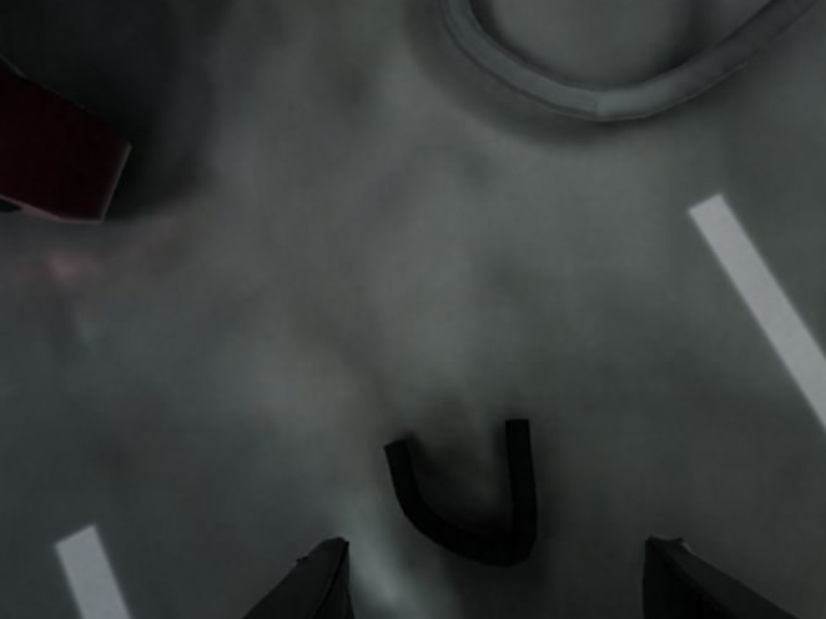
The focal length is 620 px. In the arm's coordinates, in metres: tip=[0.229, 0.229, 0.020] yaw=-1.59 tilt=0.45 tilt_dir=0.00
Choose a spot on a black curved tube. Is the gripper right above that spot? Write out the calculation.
Black curved tube: pixel (520, 451)
Spot straight below the gripper: (483, 531)
Gap right in the image ~ 0.007 m
Gap up in the image ~ 0.015 m
Image right, in the arm's axes = (cos(yaw), sin(yaw)) = (cos(-1.59), sin(-1.59)) = (-0.019, -1.000)
Image up, in the arm's axes = (-sin(yaw), cos(yaw)) = (1.000, -0.019)
Move = gap right * image right + gap up * image up = 0.007 * (-0.019, -1.000) + 0.015 * (1.000, -0.019) = (0.015, -0.007) m
Goal = tip + move = (0.229, 0.229) + (0.015, -0.007) = (0.244, 0.222) m
Distance to move = sqrt(0.015**2 + (-0.007)**2) = 0.017 m
Lined up (within 0.02 m)? 0.017 < 0.02, so yes
